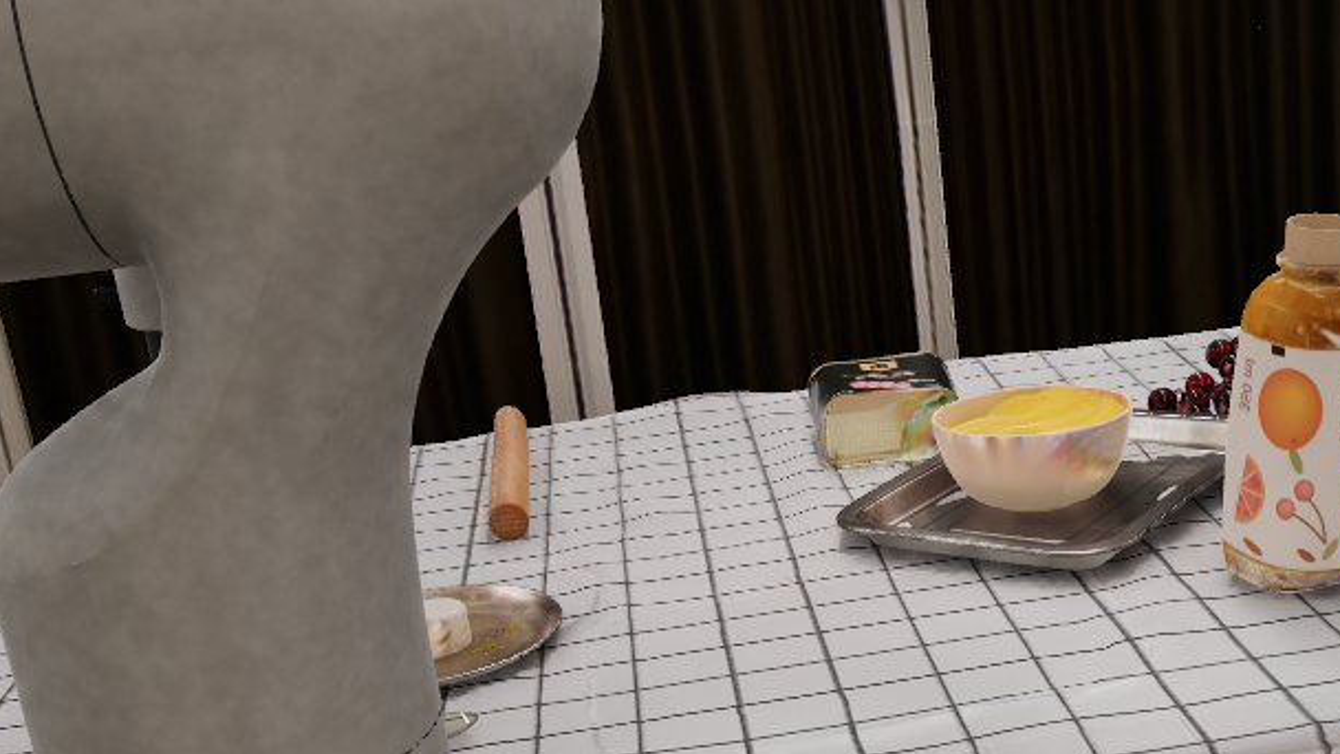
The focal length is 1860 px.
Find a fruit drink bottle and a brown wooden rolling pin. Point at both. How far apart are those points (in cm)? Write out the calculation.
Fruit drink bottle: at (1274, 536), depth ≈ 92.0 cm
Brown wooden rolling pin: at (512, 448), depth ≈ 124.8 cm
Difference in the image plane ≈ 43.9 cm
Depth difference = 124.8 - 92.0 = 32.8 cm
Distance = √(difference in the image plane² + depth difference²) = √(43.9² + 32.8²) = 54.8 cm
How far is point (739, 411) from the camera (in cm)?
136.7
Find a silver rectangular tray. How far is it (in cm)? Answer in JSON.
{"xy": [1127, 490], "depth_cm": 110.4}
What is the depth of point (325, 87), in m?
0.43
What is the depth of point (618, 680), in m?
0.92
